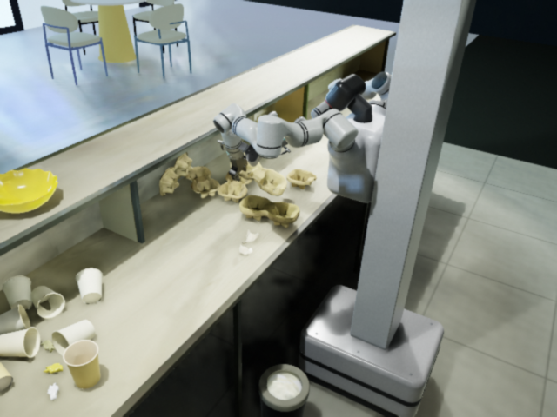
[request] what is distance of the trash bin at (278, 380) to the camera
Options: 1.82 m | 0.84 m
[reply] 1.82 m
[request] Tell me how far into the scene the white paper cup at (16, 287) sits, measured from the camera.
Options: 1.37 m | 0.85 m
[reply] 1.37 m
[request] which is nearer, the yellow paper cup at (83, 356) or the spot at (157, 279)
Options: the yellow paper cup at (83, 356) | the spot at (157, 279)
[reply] the yellow paper cup at (83, 356)
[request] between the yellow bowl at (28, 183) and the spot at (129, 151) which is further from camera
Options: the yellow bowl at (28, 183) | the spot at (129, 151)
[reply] the spot at (129, 151)
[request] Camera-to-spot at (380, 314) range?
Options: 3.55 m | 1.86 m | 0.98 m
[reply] 1.86 m
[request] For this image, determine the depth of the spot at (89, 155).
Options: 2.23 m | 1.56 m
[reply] 1.56 m
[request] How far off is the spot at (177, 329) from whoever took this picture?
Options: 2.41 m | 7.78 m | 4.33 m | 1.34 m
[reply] 1.34 m
